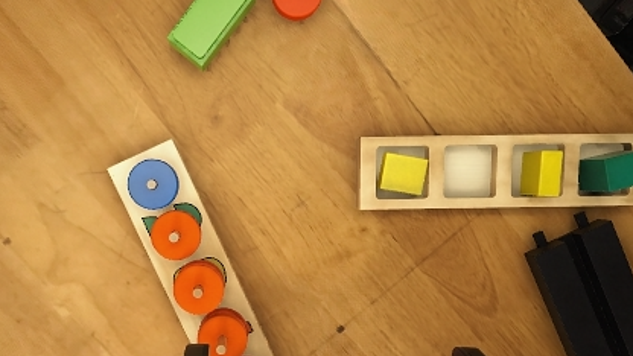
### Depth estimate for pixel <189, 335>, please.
14.5 in.

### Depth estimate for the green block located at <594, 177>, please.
16.0 in.

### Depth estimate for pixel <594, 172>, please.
15.9 in.

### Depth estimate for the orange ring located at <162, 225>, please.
14.0 in.

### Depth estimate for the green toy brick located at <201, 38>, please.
14.1 in.

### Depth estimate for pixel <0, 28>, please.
14.1 in.

